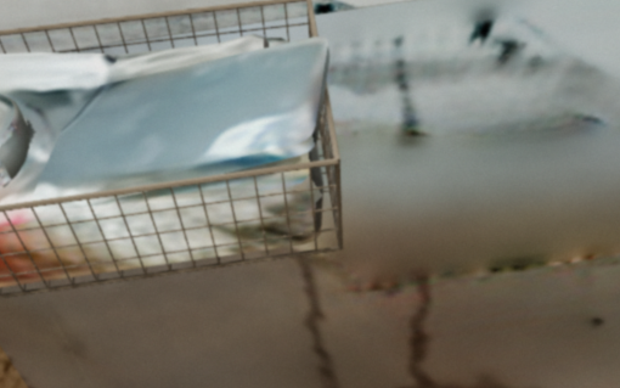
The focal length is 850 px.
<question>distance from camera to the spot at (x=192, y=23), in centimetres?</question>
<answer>Somewhere near 50.8 cm.</answer>
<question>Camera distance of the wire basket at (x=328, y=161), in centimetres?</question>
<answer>Estimated at 41.9 cm.</answer>
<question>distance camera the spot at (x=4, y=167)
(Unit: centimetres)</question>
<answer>About 46.4 cm.</answer>
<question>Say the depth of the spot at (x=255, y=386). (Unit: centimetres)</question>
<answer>I'd say 97.1 cm.</answer>
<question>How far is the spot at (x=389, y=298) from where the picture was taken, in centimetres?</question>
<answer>Its depth is about 87.8 cm.</answer>
